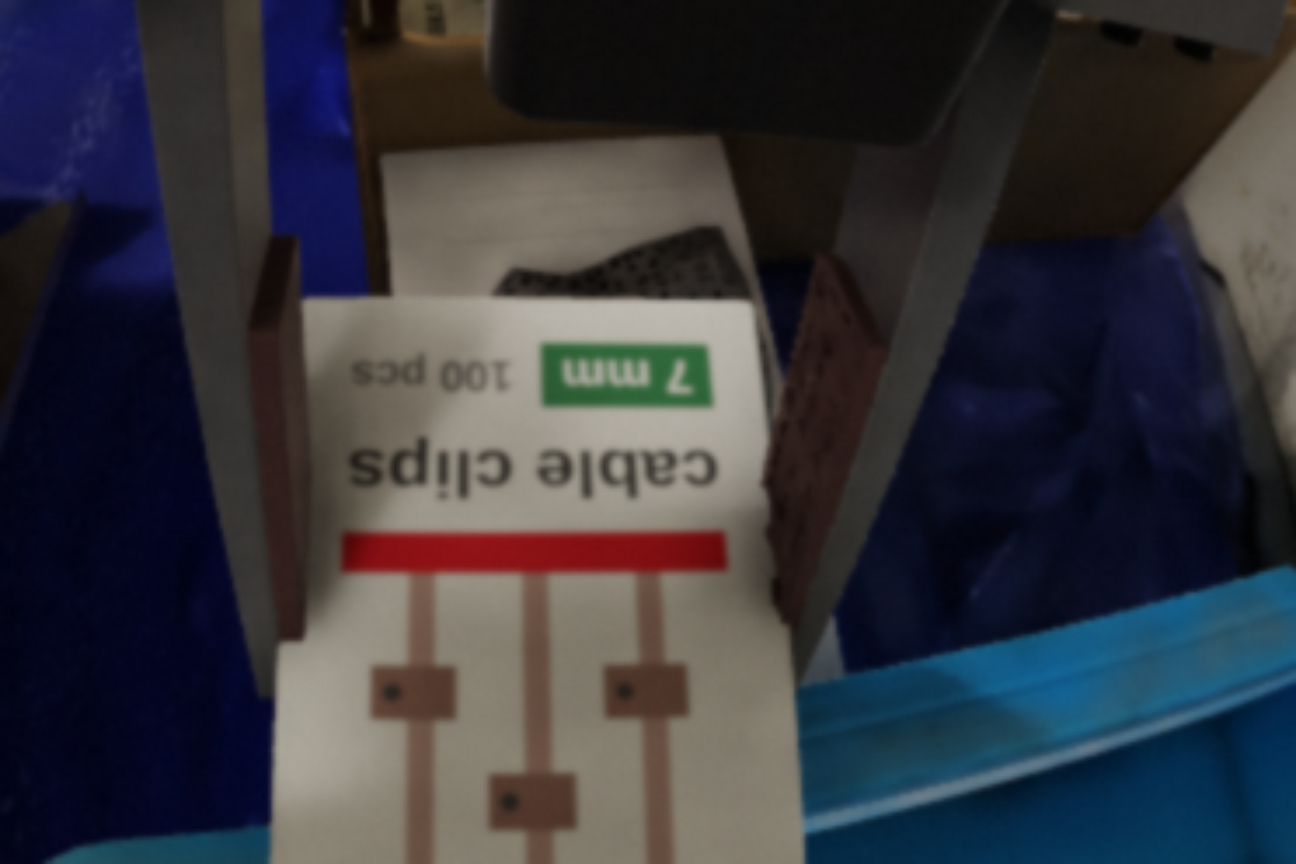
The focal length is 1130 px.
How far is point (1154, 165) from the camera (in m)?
0.461
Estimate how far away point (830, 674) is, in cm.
32.1
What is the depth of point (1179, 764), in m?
0.410
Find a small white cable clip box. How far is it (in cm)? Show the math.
Pixel: (580, 653)
Endpoints: (278, 660), (789, 660)
Span in the image = 789 − 278 = 511 px
Real span ≈ 6.1 cm
Depth = focal length × real span / span in the image = 1130 × 6.1 / 511 = 13.5 cm
